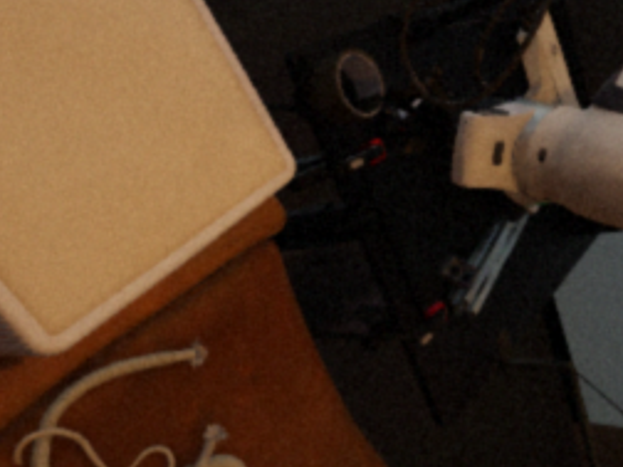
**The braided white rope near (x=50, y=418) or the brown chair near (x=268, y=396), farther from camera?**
the brown chair

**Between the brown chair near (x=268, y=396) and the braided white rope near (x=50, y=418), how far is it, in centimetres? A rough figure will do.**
about 26cm

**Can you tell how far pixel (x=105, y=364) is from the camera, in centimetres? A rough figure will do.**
about 61cm

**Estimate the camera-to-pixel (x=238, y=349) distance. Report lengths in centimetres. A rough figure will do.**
about 72cm

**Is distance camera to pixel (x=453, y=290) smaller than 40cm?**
nope

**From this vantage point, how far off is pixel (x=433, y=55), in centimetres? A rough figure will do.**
about 93cm

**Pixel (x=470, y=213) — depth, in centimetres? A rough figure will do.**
about 94cm

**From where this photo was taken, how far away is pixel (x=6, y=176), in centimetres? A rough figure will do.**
about 43cm

